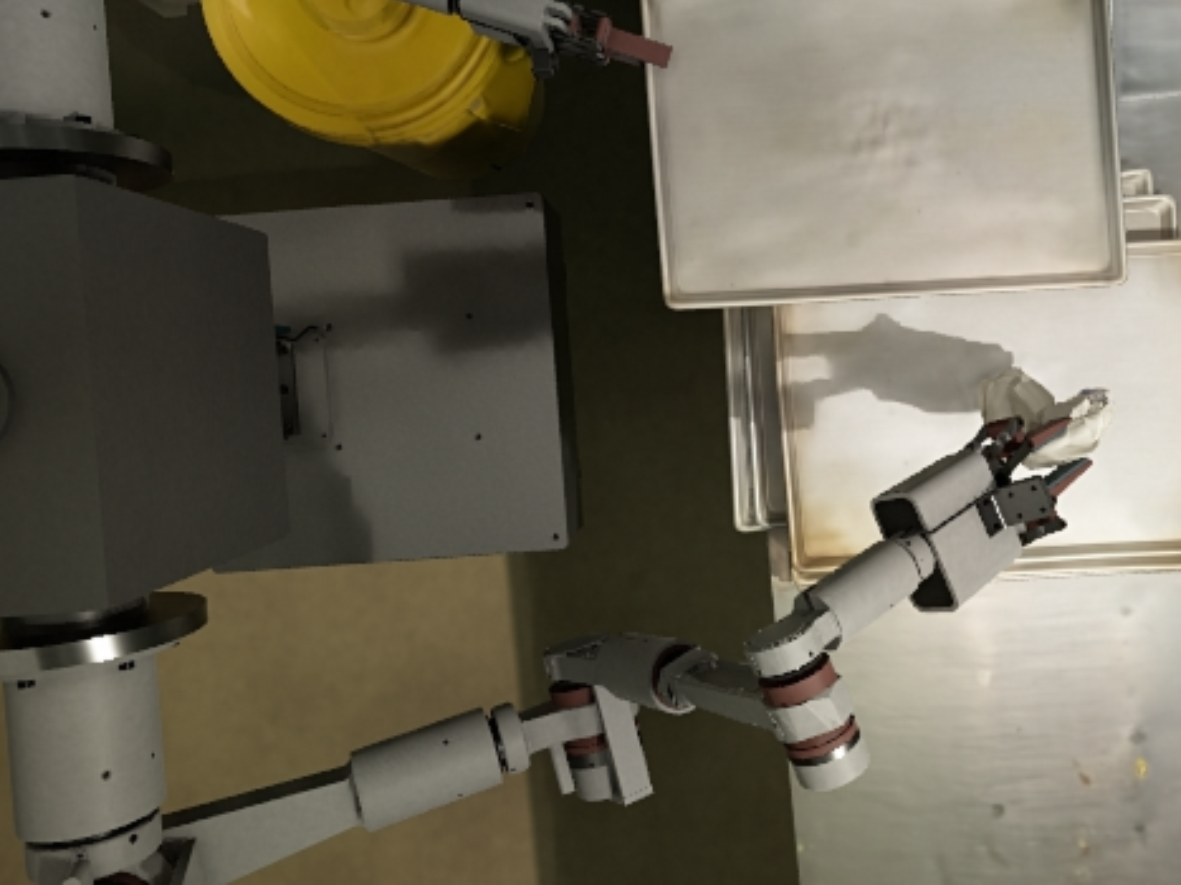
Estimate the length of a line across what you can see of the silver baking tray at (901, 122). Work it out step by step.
True span ≈ 46.6 cm
Edge pixels: (650, 144), (1117, 118)
Apparent span = √((1117 - 650)² + (144 - 118)²) = 468 px
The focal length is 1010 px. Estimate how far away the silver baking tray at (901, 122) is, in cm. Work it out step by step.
Depth = focal length · true span / apparent span = 1010 · 46.6 / 468 = 100.6 cm
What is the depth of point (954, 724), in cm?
109.5
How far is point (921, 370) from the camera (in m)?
1.039
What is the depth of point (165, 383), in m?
0.700
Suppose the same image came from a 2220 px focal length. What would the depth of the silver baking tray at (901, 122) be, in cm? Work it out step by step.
Depth = focal length · true span / apparent span = 2220 · 46.6 / 468 = 221.1 cm
